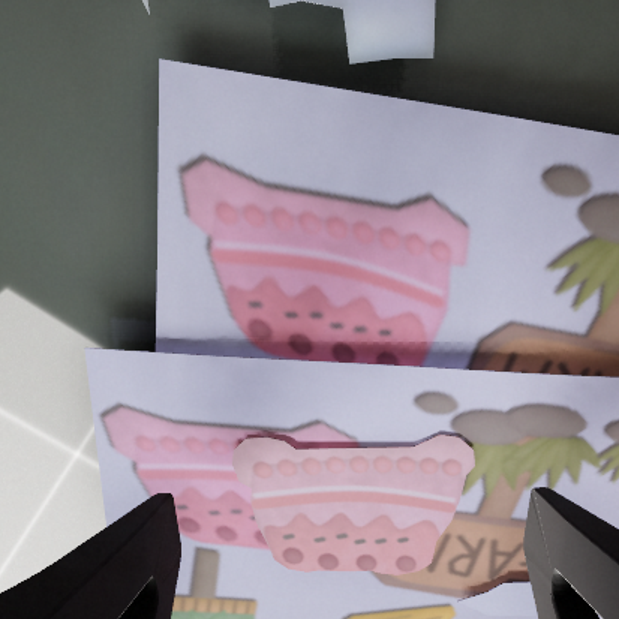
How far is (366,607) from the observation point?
0.440ft

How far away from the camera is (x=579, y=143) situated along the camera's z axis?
0.098m

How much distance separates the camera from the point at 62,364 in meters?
0.122

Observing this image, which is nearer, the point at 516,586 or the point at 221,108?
the point at 221,108

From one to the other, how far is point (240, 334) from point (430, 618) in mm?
79

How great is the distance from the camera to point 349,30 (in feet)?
0.316

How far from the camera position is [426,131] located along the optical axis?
3.88 inches

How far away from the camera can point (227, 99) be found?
0.323 ft

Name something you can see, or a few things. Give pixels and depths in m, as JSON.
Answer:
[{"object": "notched paper scrap", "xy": [393, 0], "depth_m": 0.095}]

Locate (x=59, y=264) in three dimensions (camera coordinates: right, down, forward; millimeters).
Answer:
(-44, -8, 114)

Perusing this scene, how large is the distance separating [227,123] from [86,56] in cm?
2.4

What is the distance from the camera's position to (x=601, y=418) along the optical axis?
4.46 inches

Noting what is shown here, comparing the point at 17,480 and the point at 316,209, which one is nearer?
the point at 316,209

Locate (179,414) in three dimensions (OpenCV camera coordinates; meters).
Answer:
(-0.024, 0.020, 0.116)

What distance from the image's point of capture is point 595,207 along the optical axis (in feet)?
0.332
